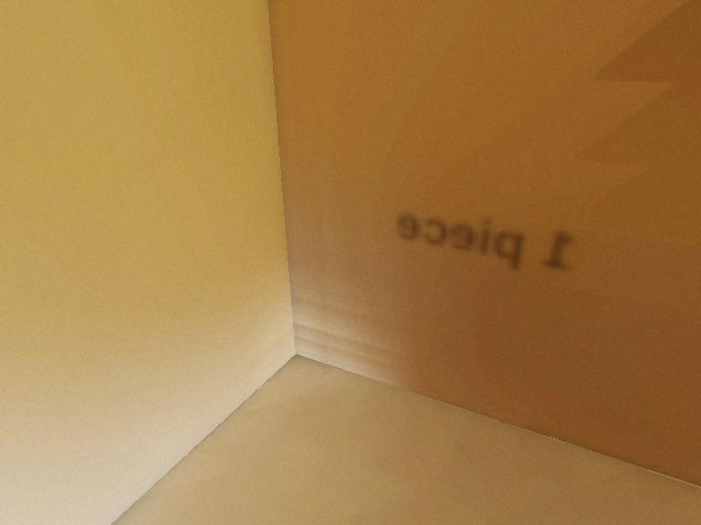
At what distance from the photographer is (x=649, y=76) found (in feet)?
1.017

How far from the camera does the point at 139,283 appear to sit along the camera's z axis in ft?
1.178

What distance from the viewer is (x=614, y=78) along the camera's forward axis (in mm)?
319

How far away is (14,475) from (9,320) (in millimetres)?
106

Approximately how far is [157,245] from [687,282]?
38.7 centimetres

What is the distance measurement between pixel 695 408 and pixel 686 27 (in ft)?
0.926

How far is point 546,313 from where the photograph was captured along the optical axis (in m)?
0.409

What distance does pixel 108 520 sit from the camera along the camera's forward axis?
387 millimetres

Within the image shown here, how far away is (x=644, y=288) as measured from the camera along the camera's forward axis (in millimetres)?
365

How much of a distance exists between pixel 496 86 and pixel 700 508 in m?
0.374

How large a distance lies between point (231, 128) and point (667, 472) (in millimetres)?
473

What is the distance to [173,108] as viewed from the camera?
349 mm

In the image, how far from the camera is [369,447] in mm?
452

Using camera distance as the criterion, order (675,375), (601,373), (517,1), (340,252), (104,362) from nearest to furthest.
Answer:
(517,1) → (104,362) → (675,375) → (601,373) → (340,252)

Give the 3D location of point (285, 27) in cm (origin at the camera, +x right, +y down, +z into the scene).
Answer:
(-5.4, -19.6, 40.7)

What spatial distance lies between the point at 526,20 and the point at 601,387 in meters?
0.299

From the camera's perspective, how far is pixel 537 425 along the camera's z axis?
46.1 centimetres

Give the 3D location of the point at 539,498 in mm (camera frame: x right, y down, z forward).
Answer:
(157, 196, 405)

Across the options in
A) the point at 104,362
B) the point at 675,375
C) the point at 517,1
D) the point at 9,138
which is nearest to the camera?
the point at 9,138

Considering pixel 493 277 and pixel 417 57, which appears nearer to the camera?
pixel 417 57

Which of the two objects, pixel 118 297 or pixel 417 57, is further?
pixel 417 57

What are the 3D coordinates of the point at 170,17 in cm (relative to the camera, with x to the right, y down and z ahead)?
(-12.2, -16.6, 33.0)
